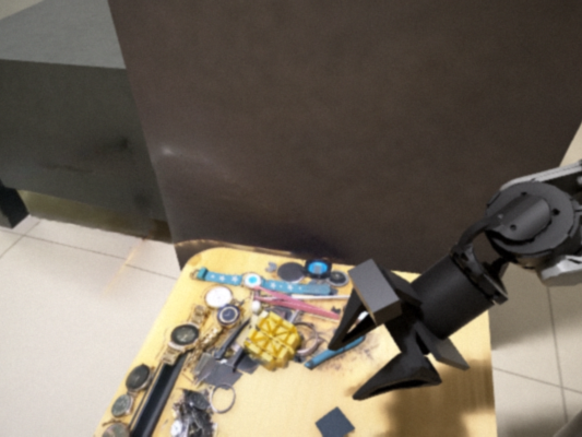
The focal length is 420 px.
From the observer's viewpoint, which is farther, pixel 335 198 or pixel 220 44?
pixel 335 198

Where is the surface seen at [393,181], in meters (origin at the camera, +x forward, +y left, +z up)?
(0.614, -0.149, 0.053)

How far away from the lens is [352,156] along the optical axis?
602 millimetres

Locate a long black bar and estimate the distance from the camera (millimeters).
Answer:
(147,412), 485 millimeters

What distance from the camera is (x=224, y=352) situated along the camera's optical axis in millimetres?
538

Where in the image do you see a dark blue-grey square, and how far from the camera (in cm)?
[337,422], 47.5 cm

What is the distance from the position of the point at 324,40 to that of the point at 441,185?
25.8 cm

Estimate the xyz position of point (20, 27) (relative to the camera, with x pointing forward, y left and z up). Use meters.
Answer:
(0.939, 0.632, 0.445)

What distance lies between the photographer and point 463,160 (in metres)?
0.565

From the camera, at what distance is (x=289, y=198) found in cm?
68.4

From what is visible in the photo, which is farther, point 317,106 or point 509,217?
point 317,106

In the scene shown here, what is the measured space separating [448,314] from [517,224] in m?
0.092

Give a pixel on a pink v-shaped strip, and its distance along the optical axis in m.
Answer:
[303, 306], 0.590 m

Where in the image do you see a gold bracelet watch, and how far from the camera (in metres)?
[181, 342], 0.538 metres

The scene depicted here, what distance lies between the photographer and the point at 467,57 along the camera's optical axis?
1.573 feet

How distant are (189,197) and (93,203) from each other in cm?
43.1

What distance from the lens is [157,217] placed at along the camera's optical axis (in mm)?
1004

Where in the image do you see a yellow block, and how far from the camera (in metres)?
[272, 341], 0.525 metres

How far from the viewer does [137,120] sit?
2.687ft

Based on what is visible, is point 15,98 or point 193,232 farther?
point 15,98

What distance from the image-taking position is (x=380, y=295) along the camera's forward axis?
31.7 cm

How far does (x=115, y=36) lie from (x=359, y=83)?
620 mm
